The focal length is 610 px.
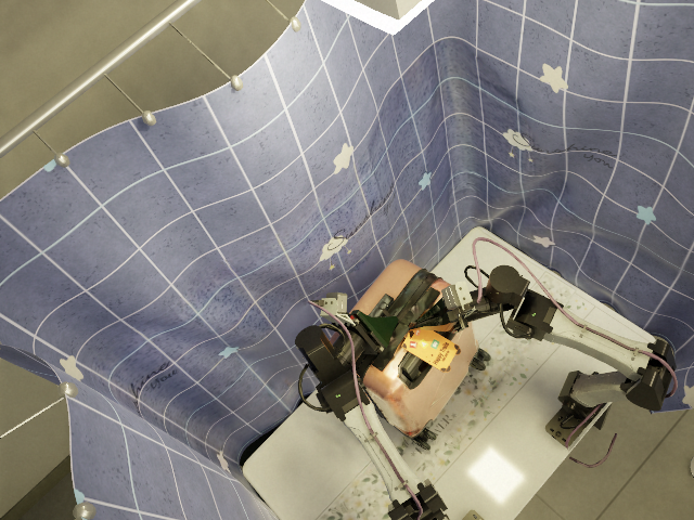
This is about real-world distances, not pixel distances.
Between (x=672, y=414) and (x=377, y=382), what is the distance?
4.641 feet

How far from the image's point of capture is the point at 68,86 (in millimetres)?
818

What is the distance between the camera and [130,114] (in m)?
1.875

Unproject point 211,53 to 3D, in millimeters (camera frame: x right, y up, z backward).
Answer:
(-434, 664, -1950)

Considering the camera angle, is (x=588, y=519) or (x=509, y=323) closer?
(x=509, y=323)

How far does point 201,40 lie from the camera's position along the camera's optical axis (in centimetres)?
189.8

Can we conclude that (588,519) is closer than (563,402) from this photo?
No

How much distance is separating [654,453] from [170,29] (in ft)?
6.884

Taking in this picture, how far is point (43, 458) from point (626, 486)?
2219 mm

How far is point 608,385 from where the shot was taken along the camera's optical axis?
1.240 meters

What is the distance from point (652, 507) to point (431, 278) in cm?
130.8

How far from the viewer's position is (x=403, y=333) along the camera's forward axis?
50.04 inches

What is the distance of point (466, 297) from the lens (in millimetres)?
1118

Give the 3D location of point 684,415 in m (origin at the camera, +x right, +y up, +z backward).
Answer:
(1.180, -0.543, -2.119)

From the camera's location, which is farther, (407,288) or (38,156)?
(38,156)

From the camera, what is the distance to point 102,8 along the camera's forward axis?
1642mm

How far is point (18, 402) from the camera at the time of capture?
2.215 meters
